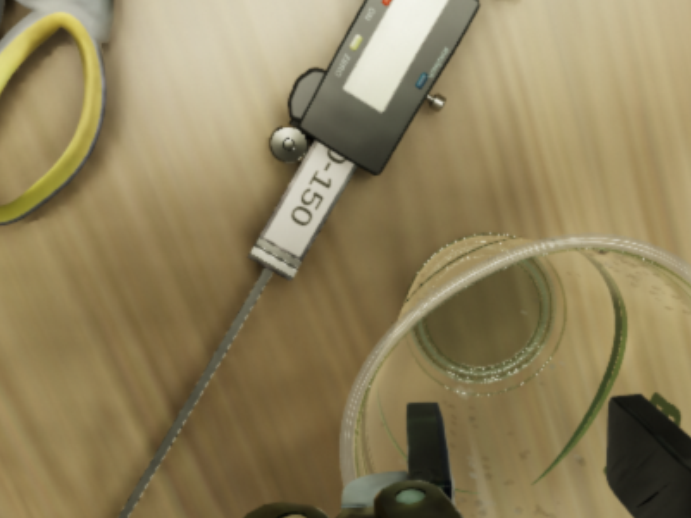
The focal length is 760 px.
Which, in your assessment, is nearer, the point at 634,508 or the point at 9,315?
the point at 634,508

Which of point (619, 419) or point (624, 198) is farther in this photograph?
point (624, 198)

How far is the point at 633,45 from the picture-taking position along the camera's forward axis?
0.238 metres

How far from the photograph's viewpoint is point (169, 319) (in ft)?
0.856

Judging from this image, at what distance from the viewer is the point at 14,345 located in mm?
264

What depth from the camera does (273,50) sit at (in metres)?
0.241

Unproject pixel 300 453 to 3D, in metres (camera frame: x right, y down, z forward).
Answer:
(-0.016, 0.069, 0.271)

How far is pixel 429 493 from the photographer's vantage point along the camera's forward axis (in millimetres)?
118

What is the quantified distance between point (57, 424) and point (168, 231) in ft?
0.261

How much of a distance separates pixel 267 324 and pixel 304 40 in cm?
9.4

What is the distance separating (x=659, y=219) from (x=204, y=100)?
0.509ft

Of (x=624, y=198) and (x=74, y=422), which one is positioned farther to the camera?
(x=74, y=422)

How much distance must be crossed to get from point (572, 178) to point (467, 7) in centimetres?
6.6

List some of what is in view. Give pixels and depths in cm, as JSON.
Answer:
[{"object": "digital calipers", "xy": [393, 80], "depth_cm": 22.8}]

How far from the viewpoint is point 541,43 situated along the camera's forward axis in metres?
0.239

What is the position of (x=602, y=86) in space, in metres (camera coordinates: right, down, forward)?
(0.083, -0.056, 0.241)

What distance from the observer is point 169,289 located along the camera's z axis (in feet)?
0.849

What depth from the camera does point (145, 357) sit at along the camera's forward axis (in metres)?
0.264
